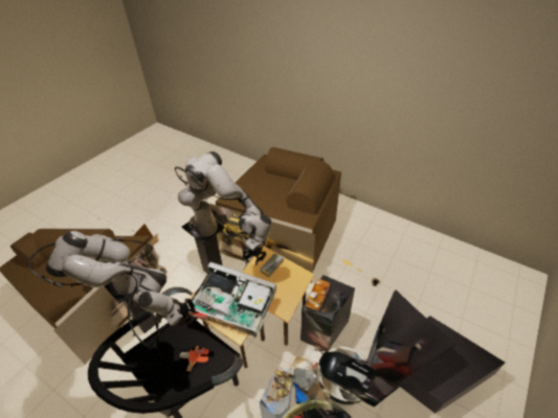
dist the black chair @ <163, 384> to the black box @ <318, 335> (m)	0.94
distance camera to the black chair @ <163, 384> (m)	1.86
pixel <248, 269> distance from lens (m)	2.36
spatial distance pixel <180, 347> to the orange rectangular box @ <324, 286> (m)	0.90
farther target (pixel <210, 255>, the orange rectangular box @ <324, 286>)	pixel <210, 255>
pixel <346, 305> camera depth (m)	2.21
the black box @ <318, 335> depth estimate (m)	2.24
pixel <241, 274>–pixel <346, 305> distance (m)	0.68
